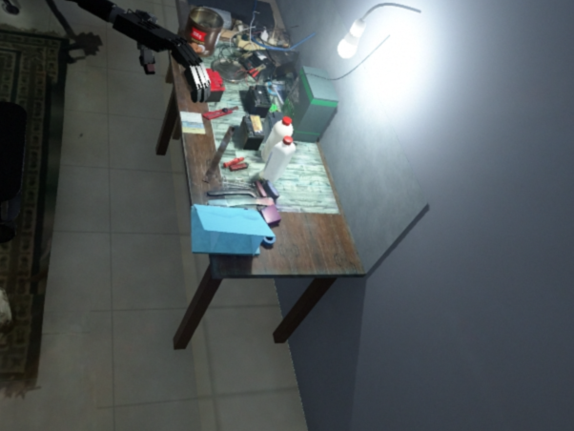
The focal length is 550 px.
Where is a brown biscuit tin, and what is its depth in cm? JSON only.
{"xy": [204, 40], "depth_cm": 239.9}
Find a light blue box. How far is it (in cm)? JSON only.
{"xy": [205, 228], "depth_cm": 168.4}
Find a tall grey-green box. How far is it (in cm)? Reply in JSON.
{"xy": [305, 125], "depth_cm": 225.4}
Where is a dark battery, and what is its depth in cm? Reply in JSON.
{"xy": [258, 107], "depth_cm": 228.1}
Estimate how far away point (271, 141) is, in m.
2.11
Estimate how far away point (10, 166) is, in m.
2.15
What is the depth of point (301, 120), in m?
2.23
